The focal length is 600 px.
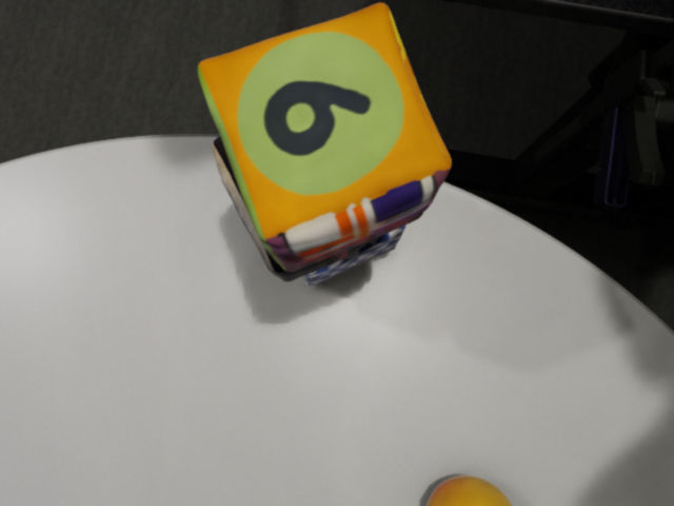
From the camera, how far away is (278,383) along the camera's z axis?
0.45 meters

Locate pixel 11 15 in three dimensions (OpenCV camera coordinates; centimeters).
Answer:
(-69.5, -50.7, 125.5)

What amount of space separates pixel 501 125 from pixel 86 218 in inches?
38.84

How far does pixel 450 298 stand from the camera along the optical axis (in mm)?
460

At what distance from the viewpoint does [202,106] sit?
4.065 ft

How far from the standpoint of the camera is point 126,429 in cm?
43.8

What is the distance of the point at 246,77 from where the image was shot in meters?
0.23

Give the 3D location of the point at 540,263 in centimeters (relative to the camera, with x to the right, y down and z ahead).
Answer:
(15.5, 0.8, 46.6)

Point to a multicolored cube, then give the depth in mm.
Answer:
(338,105), 230 mm

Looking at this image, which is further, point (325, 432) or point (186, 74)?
point (186, 74)

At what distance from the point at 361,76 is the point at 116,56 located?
117.6cm

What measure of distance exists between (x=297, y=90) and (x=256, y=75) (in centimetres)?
1.7

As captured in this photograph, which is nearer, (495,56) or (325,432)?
(325,432)

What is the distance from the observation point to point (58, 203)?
1.513 feet

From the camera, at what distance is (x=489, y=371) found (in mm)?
453

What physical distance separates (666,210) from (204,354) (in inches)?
38.38

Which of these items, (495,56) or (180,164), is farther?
(495,56)

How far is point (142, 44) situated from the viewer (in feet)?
4.12
